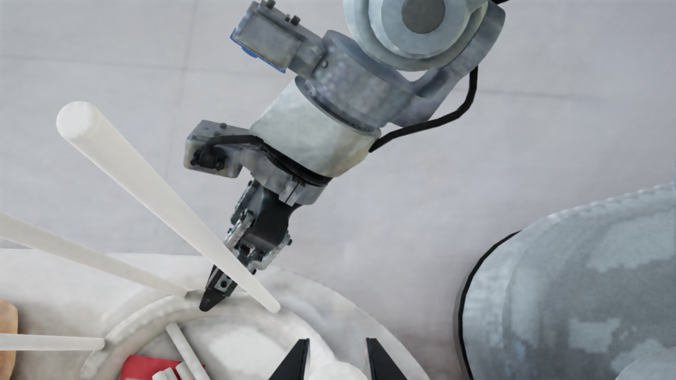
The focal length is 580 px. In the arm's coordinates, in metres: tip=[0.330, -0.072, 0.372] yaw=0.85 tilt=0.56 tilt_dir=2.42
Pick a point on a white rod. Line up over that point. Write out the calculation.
White rod: at (54, 342)
Spot straight below the gripper: (337, 354)
Error right in the picture ≈ -0.196 m
Error up in the picture ≈ 0.008 m
Picture right, in the arm's axes = (cos(yaw), sin(yaw)) = (cos(0.85), sin(0.85)) = (0.660, 0.751)
Picture up, in the arm's axes = (-sin(yaw), cos(yaw)) = (-0.751, 0.660)
Move = error right × picture right + error up × picture up = -0.196 × (0.660, 0.751) + 0.008 × (-0.751, 0.660) = (-0.135, -0.142) m
Goal = tip + move = (0.330, -0.072) + (-0.135, -0.142) = (0.195, -0.214) m
Distance to move = √((-0.135)² + (-0.142)²) = 0.196 m
Already lined up (within 0.02 m)? 0.196 ≥ 0.02, so no
